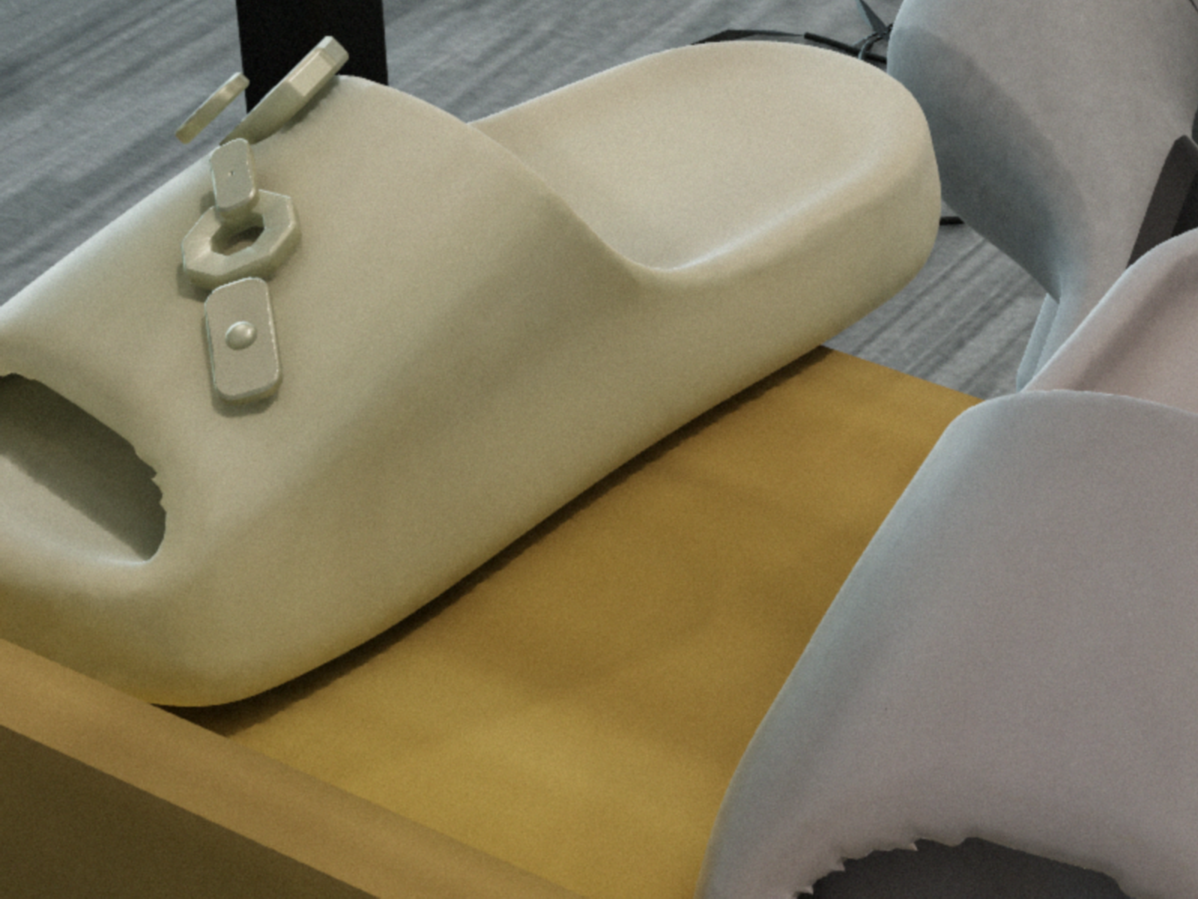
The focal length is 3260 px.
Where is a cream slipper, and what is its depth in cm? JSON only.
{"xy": [157, 388], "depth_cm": 56.8}
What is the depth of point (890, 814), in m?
0.491
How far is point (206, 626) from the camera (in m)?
0.559
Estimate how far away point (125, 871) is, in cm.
45.2
